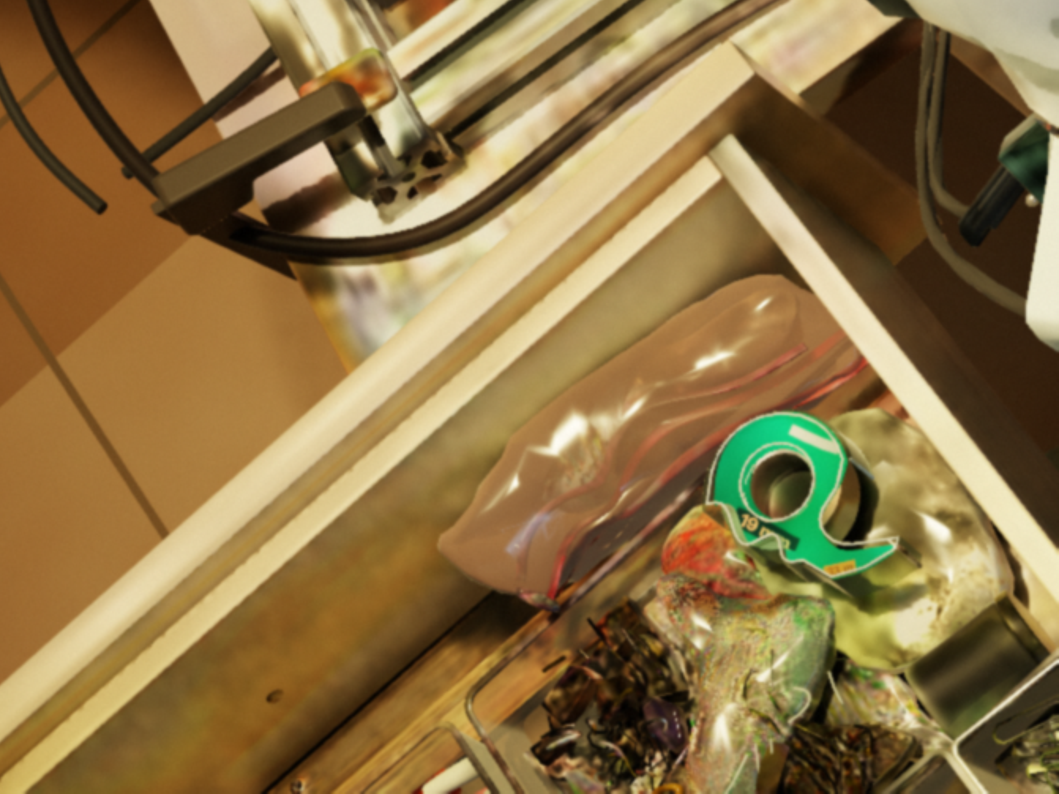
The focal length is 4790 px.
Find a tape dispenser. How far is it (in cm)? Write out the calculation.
Position in the image: (783, 482)
Endpoints: (733, 432), (888, 587)
Size in pixels = sqrt((888 - 733)^2 + (587 - 432)^2) = 219 px
Real size ≈ 8.7 cm
Depth = focal length * real size / size in pixels = 4790 * 8.7 / 219 = 190.3 cm
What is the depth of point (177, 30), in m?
2.081
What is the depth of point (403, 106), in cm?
196.5
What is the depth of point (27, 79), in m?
3.086
